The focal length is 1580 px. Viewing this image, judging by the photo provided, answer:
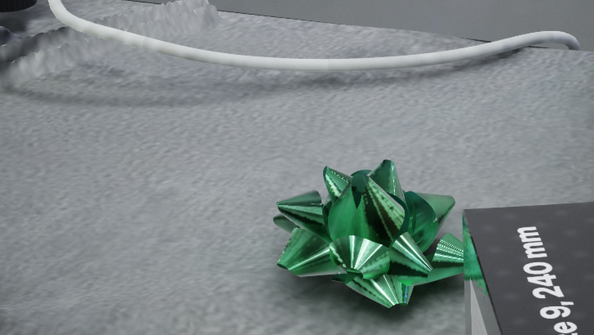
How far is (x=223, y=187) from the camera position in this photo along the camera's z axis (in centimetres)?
58.5

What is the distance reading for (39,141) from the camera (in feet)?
2.071

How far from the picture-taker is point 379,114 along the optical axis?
63.6cm

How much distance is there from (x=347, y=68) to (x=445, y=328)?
0.657ft

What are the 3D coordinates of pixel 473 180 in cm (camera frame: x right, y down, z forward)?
(6.4, 0.5, 57.8)

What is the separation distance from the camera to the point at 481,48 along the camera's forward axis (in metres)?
0.677

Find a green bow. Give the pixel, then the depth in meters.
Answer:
[397, 230], 0.496 meters

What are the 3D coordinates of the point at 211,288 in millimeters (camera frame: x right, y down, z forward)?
(-27, 39, 509)

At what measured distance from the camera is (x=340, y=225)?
50.9 centimetres

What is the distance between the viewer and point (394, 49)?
70.0 centimetres

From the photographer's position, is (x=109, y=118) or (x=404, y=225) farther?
(x=109, y=118)

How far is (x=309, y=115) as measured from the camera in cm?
63.9

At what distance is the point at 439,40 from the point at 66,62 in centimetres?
16.6

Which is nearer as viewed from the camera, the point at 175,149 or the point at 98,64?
the point at 175,149

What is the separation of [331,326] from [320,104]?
0.575 ft

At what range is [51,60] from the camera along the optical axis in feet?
2.298

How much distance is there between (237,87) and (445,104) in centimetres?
9.0
